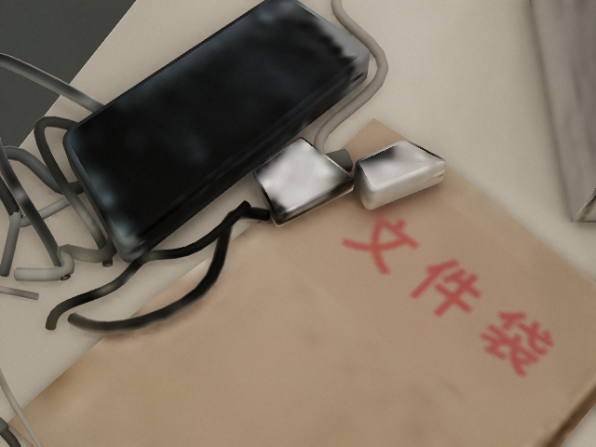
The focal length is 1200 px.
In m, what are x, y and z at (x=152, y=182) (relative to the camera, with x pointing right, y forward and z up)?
(-0.102, 0.842, 0.029)

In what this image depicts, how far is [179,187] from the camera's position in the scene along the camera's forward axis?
841 millimetres

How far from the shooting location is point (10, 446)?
31.58 inches

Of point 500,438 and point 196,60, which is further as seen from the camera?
point 196,60

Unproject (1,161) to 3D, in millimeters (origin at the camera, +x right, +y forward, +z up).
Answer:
(-212, 859, 44)

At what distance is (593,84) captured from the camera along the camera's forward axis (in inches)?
31.76

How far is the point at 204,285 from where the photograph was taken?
0.84 metres

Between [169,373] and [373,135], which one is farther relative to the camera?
[373,135]

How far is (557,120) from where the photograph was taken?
899 millimetres

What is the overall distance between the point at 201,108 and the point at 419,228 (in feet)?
0.59

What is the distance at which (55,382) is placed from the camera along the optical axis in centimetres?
82.1

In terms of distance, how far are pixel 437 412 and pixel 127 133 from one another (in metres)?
0.29

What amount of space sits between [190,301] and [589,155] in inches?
11.56

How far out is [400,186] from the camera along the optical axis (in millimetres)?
857

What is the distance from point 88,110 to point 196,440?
25.3cm

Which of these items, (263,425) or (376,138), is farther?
(376,138)

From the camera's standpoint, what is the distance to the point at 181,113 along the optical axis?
34.03 inches

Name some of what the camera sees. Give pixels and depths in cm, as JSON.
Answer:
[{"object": "black power adapter", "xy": [282, 60], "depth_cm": 88.4}, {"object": "small white block", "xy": [400, 171], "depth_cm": 84.9}, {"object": "charger plug", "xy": [281, 187], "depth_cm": 86.0}]
